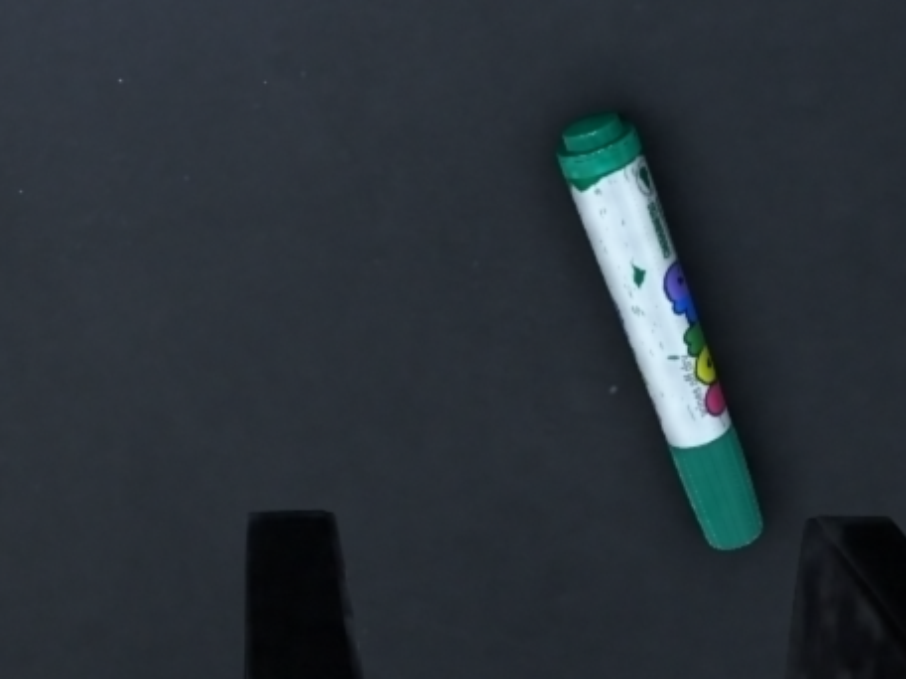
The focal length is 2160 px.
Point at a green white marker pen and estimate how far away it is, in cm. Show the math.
Position in the image: (618, 213)
Opposite edges: (587, 115), (697, 446)
Size in pixels = sqrt((697 - 587)^2 + (446 - 115)^2) = 349 px
Actual size ≈ 8.9 cm
Distance from the camera = focal length * actual size / size in pixels = 2160 * 8.9 / 349 = 55.1 cm
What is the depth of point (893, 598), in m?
0.153
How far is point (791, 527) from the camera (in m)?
0.563
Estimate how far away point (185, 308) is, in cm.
57.3
